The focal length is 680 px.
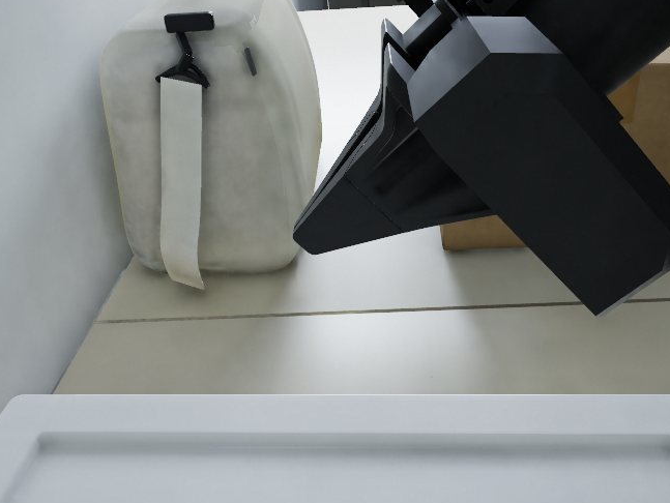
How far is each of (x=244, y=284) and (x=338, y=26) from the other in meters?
1.143

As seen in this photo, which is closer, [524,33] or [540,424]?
[524,33]

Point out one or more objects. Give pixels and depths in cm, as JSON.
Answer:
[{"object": "fabric bag", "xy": [178, 106], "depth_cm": 65.9}]

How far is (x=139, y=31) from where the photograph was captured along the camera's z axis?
68.6 cm

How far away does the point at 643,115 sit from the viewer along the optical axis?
0.672m

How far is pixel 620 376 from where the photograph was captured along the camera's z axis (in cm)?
57.2

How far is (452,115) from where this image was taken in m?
0.124

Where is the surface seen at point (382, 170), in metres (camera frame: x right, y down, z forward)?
(0.015, -0.025, 0.212)

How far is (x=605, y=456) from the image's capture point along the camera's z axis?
21.1cm

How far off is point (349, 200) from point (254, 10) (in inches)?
23.28

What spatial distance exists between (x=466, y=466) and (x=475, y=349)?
415 mm

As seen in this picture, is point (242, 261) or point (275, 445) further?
point (242, 261)

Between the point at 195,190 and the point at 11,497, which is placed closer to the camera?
the point at 11,497

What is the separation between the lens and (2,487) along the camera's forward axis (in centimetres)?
21.7

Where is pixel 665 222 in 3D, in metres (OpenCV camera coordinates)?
(0.064, -0.006, 0.131)

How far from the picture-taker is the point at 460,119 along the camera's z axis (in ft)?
0.404

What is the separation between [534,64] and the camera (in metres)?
0.120

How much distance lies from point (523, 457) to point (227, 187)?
53.9 centimetres
